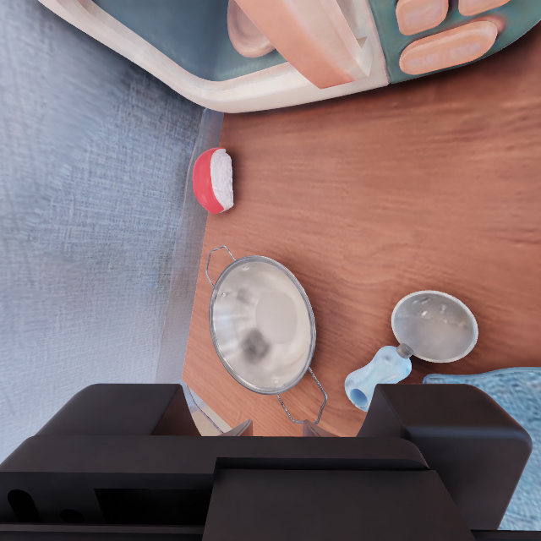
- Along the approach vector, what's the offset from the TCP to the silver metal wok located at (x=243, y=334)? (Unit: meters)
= 0.080
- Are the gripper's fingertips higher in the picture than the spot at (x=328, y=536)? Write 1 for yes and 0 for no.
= 1
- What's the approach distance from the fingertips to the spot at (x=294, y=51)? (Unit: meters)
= 0.029
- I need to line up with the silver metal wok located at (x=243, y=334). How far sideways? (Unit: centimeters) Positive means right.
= -2.9
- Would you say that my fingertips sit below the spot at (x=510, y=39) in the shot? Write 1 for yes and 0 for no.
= 1
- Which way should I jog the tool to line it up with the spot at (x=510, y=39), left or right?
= right
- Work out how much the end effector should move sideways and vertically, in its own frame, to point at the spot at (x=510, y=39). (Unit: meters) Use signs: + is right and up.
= 0.098, 0.190
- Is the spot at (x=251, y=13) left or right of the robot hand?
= left
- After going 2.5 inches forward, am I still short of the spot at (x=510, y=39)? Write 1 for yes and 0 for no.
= 0
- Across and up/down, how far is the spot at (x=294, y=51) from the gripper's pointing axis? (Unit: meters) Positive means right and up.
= 0.006, 0.188
